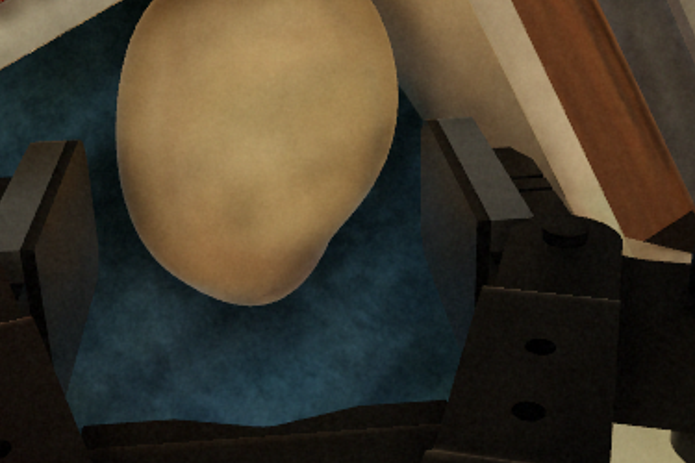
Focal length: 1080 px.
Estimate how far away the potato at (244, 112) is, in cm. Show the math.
Real size ≈ 4.1 cm
Edges: (131, 37), (366, 194)
Size in the image = √((366 − 131)² + (194 − 37)²) = 283 px
Distance from the camera = focal length × real size / size in the image = 1080 × 4.1 / 283 = 15.6 cm
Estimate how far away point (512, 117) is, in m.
0.159
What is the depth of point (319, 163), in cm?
15.0
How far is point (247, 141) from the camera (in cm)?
14.9
